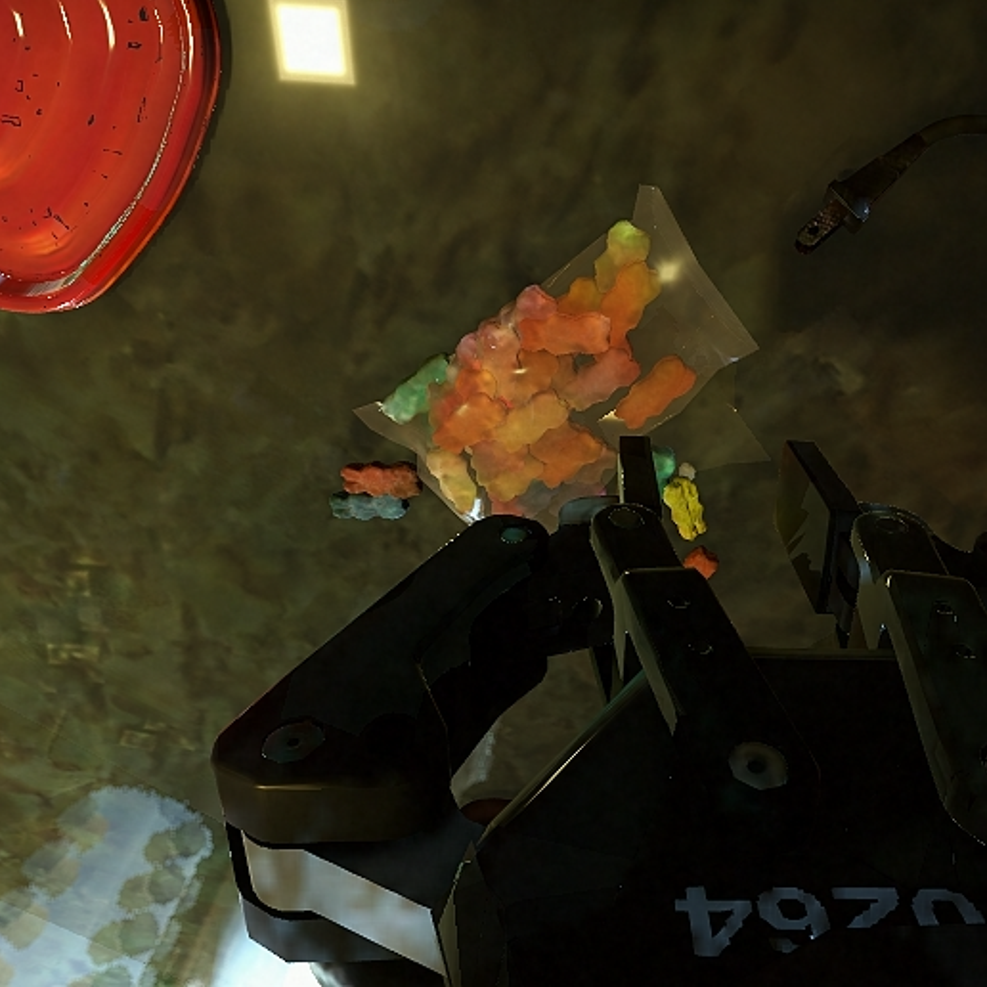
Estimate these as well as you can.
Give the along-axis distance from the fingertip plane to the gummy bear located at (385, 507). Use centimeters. 11.6 cm
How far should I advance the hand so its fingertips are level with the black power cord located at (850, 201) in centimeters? 7.6 cm
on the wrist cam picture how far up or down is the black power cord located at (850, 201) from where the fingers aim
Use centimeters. 5.4 cm up
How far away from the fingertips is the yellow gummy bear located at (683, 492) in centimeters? 12.0 cm
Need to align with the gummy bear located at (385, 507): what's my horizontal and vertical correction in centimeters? 11.0 cm to the left, then 6.8 cm down
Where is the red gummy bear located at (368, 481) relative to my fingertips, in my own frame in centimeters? 11.5 cm to the left, then 5.5 cm down, then 11.4 cm forward
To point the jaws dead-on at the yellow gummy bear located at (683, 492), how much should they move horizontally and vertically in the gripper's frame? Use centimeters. 0.9 cm to the right, then 5.7 cm down
